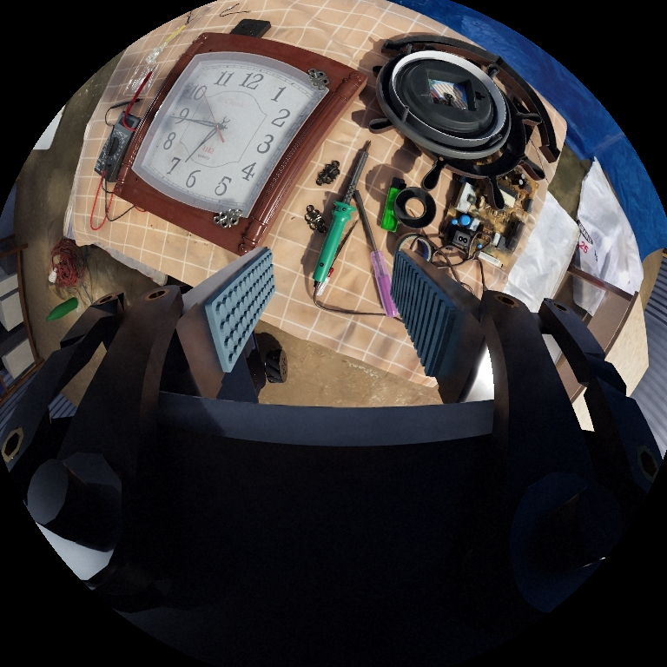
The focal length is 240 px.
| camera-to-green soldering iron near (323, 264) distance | 0.323 m |
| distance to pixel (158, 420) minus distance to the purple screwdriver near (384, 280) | -0.318 m |
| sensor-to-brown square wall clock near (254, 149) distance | 0.241 m |
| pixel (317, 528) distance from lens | 0.014 m |
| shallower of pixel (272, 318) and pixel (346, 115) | pixel (346, 115) |
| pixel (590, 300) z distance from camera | 0.812 m |
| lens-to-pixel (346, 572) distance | 0.011 m |
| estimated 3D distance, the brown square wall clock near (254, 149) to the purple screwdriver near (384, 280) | 0.260 m |
